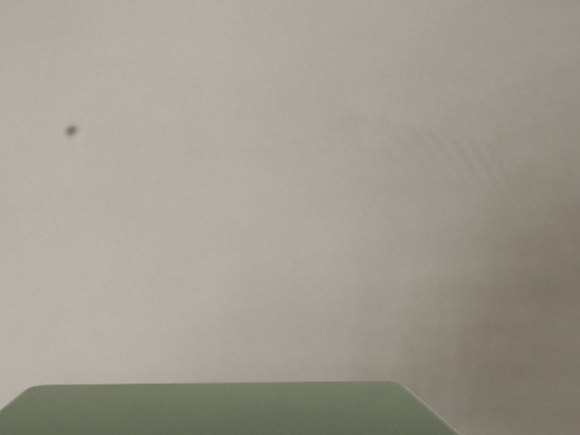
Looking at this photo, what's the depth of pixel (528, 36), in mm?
It's roughly 185 millimetres from the lens.
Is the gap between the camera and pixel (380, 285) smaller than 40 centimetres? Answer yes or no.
yes
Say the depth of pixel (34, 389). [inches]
Roughly 3.6 inches.
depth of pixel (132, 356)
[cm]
I'd estimate 16.9 centimetres.
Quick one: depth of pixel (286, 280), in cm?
It's about 17.2 centimetres away.
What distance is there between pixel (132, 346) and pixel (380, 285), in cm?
That's roughly 5.5 centimetres.
